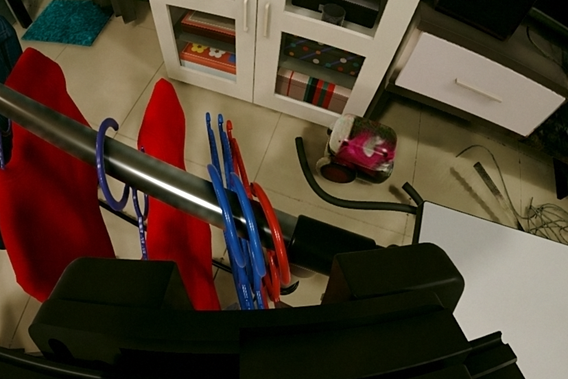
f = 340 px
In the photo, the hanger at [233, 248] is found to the left of the gripper.
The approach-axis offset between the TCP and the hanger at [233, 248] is three centimetres.
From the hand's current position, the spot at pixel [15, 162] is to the left.
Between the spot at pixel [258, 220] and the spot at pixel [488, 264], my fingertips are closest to the spot at pixel [258, 220].
